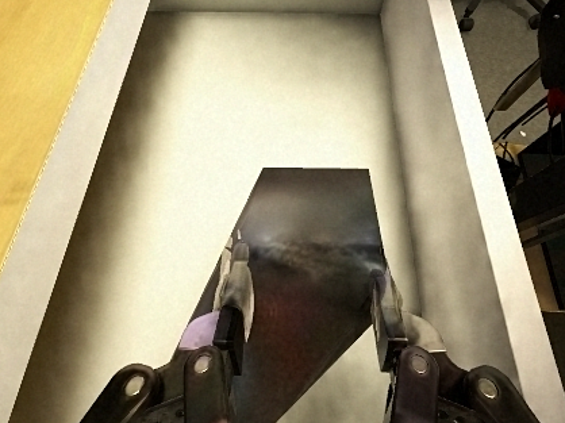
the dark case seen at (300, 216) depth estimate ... 14.5 centimeters
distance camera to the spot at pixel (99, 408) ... 9.4 centimeters
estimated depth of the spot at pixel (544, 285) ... 81.3 centimeters
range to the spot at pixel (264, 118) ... 29.8 centimeters
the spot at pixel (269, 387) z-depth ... 11.9 centimeters
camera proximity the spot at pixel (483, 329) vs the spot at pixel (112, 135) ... The spot at pixel (483, 329)
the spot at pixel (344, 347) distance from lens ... 13.3 centimeters
